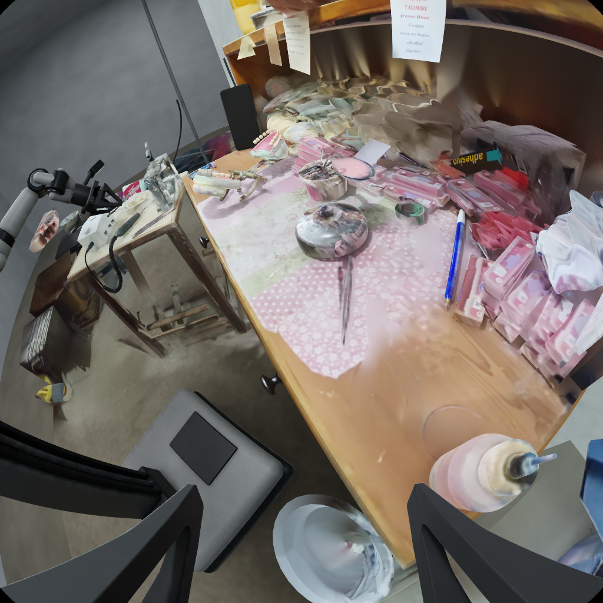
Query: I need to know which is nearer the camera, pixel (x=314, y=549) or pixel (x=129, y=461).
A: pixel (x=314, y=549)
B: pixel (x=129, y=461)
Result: A
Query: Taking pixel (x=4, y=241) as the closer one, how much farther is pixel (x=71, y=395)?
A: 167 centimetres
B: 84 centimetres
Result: B
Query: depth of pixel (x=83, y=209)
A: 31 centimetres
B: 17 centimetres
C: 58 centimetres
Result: C
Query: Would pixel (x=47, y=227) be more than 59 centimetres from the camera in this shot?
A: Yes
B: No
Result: A
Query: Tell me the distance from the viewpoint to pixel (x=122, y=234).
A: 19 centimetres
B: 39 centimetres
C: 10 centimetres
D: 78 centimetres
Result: D
